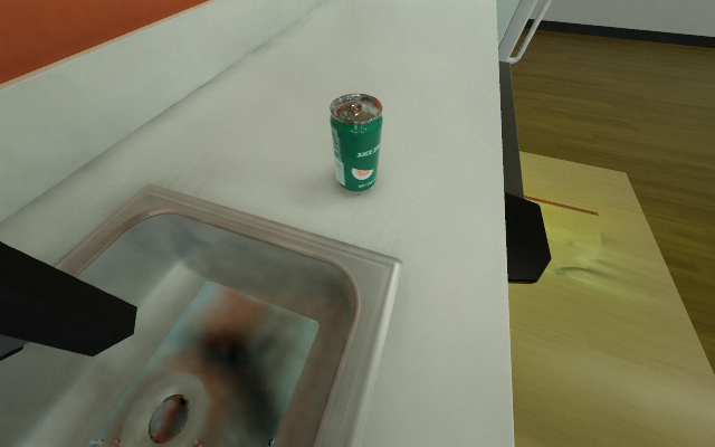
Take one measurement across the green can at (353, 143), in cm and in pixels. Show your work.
True size: about 5.4 cm
Endpoints: (332, 143), (380, 143)
Size in pixels = 380 - 332 = 48 px
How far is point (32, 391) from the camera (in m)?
0.225
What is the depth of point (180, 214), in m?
0.276
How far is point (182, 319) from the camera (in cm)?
31.4
